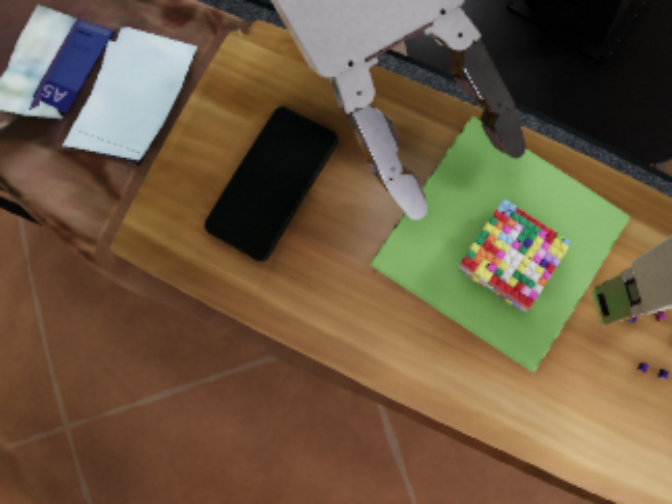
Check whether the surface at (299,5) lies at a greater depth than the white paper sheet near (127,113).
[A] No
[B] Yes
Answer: A
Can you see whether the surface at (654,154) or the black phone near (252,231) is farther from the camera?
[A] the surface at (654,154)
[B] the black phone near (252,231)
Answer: A
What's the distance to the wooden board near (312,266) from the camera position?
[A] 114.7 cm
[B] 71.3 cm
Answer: B
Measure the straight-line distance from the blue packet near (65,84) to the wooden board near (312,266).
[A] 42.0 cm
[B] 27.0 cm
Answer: A
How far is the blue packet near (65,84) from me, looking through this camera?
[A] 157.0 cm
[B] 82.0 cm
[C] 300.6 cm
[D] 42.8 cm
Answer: B
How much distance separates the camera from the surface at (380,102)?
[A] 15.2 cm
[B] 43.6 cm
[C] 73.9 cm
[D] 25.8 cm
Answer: C
